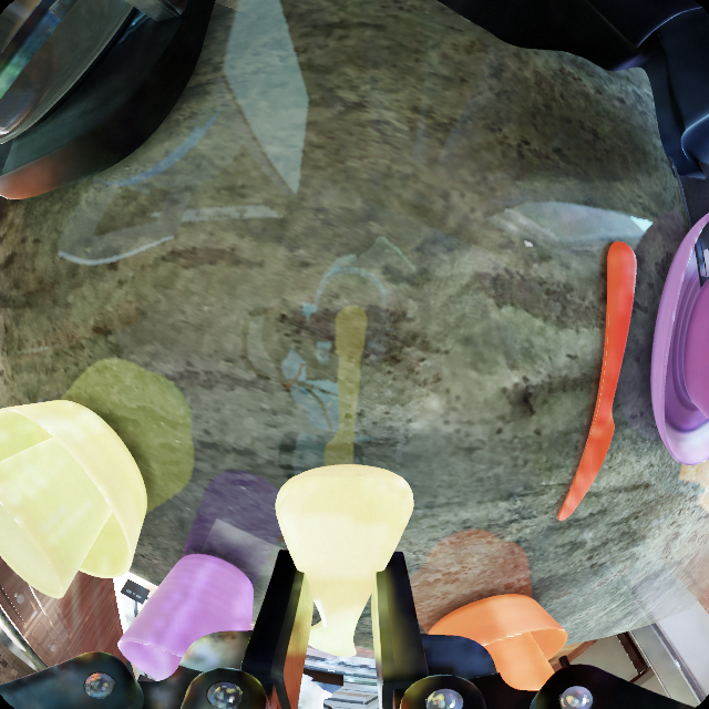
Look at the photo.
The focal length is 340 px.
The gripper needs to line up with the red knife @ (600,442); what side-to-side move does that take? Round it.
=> 15 cm to the right
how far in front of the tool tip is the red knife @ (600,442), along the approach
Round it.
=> 9 cm
